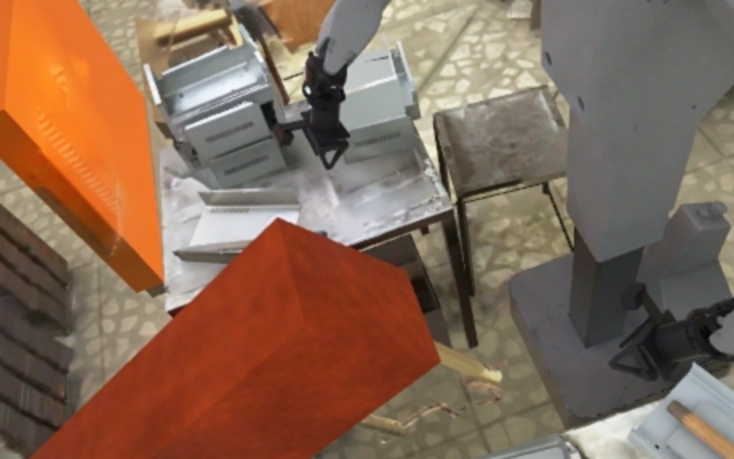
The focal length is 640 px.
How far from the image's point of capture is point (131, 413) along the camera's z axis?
1.444 meters

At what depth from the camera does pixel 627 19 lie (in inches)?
33.64

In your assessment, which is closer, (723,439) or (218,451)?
(723,439)

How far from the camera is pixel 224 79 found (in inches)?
67.11

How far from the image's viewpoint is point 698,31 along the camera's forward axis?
90.6 cm

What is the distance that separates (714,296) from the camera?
1630 mm

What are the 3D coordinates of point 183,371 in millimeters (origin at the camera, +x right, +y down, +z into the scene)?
(-387, 300, 1360)

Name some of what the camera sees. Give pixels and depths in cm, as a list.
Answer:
- long red box (255, 365): 120.7 cm

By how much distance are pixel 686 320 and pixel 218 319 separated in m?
0.884

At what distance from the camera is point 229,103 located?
5.169ft

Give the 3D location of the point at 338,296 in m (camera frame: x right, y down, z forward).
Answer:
(-0.058, 0.135, 1.287)

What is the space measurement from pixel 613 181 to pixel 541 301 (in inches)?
33.24

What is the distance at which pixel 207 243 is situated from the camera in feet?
5.326

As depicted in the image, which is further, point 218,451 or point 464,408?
point 464,408

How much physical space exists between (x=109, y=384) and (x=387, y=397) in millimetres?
667

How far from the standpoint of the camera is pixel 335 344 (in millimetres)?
1232

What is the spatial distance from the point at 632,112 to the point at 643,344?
366 millimetres
